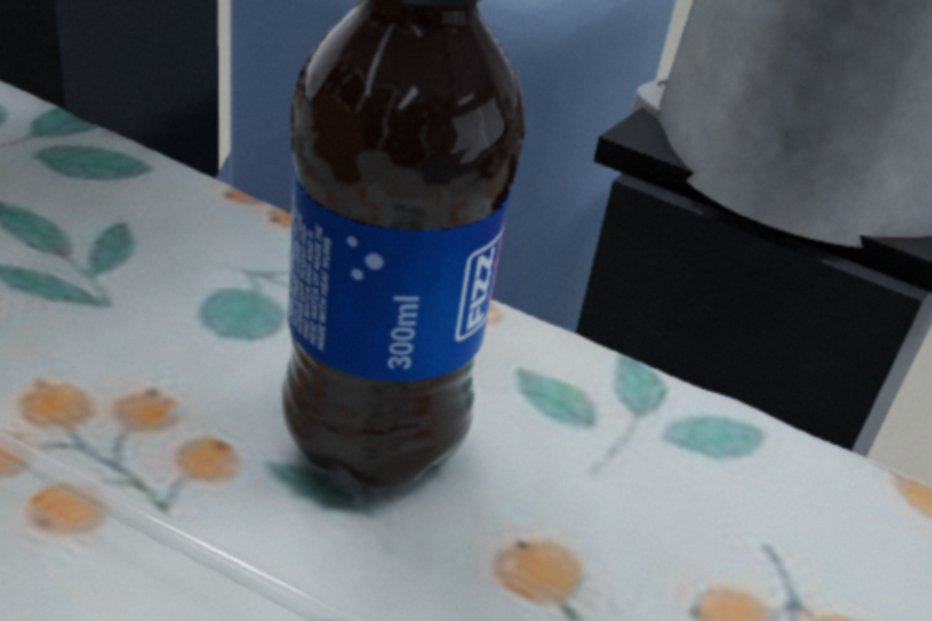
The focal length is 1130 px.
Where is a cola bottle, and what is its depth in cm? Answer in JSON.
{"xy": [390, 177], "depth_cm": 26.1}
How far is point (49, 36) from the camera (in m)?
0.678
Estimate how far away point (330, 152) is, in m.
0.264
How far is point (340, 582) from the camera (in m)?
0.307
